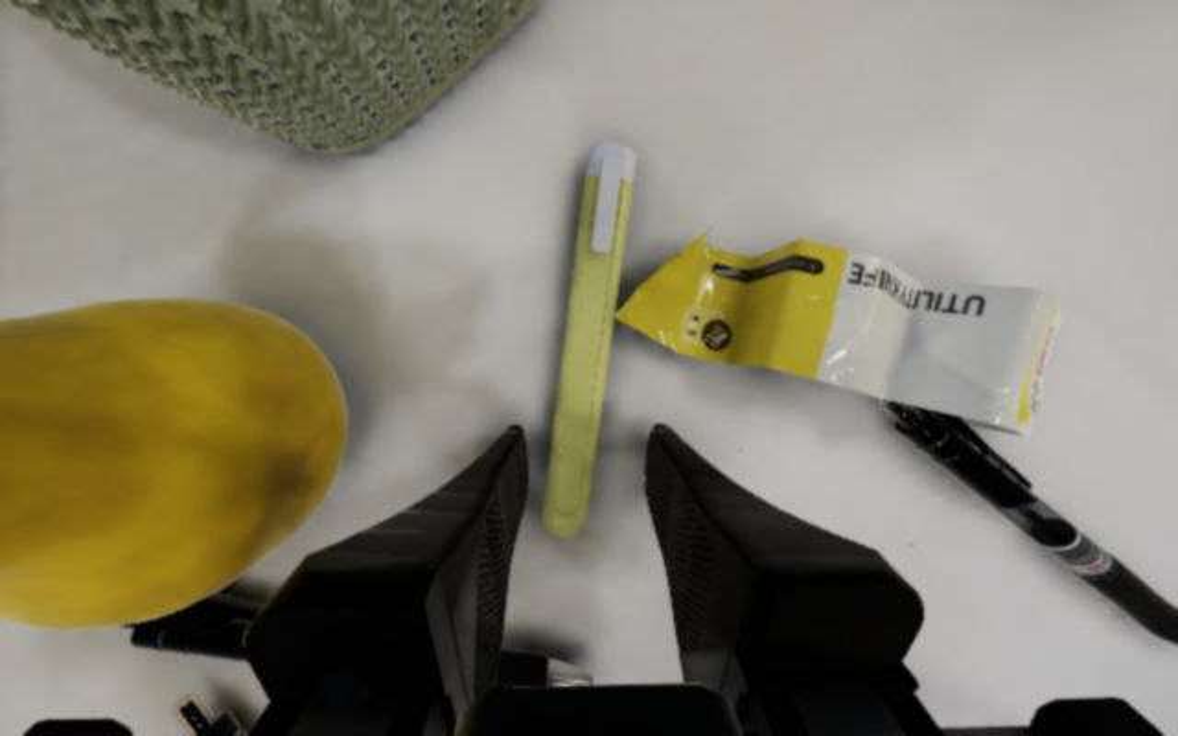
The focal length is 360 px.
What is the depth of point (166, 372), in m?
0.07
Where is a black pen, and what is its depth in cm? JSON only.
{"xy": [941, 440], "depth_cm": 11.7}
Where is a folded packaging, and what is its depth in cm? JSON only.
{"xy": [770, 306], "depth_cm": 10.7}
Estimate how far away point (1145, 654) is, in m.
0.13
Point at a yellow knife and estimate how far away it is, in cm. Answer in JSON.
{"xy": [586, 311], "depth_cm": 11.2}
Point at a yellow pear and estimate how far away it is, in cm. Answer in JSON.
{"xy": [175, 468], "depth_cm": 6.5}
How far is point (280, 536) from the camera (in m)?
0.09
